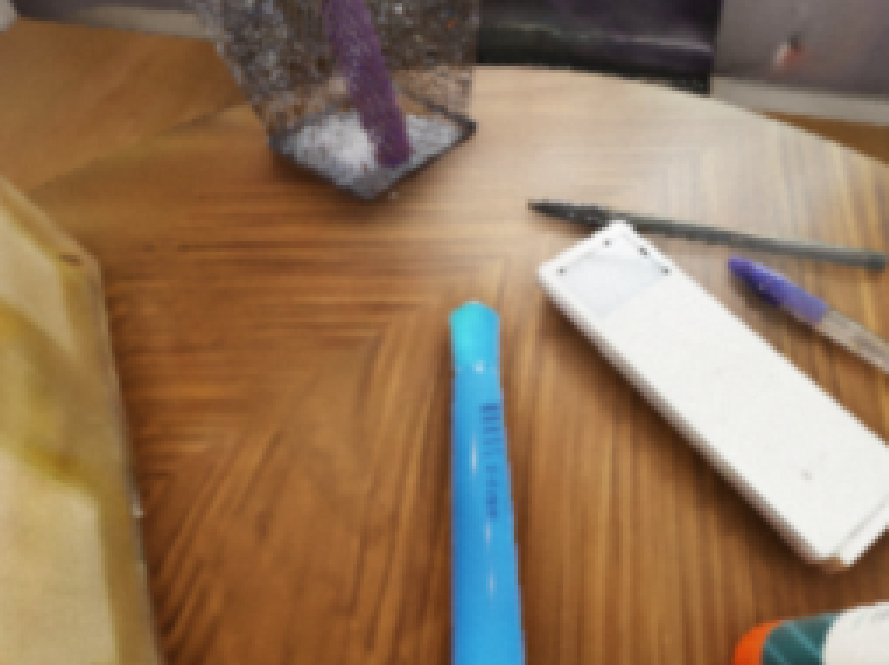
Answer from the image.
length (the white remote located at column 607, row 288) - 5.0 inches
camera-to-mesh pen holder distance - 10.4 inches
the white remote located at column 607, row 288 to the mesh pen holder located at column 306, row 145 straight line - 6.5 inches
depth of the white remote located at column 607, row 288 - 8.0 inches
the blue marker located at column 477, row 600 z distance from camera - 5.7 inches
